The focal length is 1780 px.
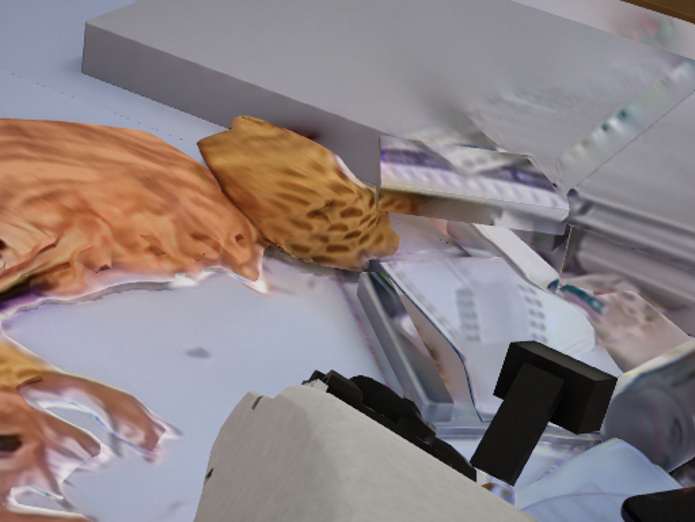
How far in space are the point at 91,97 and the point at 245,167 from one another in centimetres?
24.3

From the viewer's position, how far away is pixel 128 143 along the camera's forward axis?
57.87 inches

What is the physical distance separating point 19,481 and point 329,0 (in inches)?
31.75

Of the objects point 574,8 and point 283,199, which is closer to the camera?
point 283,199

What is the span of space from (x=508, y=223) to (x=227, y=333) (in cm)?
24.2

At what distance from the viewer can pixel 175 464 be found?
3.638 feet

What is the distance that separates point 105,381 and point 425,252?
334mm

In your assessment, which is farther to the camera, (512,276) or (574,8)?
(574,8)

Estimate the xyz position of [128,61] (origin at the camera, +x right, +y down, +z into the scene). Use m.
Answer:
(-0.197, -0.179, 1.598)

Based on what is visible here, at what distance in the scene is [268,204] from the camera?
135.4cm

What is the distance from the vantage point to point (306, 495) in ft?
1.581

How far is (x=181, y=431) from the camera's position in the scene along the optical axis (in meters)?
1.141

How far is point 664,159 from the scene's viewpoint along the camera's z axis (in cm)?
144.4

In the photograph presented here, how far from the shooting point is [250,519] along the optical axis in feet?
1.681

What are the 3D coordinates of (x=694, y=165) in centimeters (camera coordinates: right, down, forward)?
(28.1, -7.8, 144.4)

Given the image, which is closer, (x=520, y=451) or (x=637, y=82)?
(x=520, y=451)

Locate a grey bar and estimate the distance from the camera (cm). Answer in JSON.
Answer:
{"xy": [403, 364], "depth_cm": 121.8}

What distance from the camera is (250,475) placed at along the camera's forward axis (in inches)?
21.46
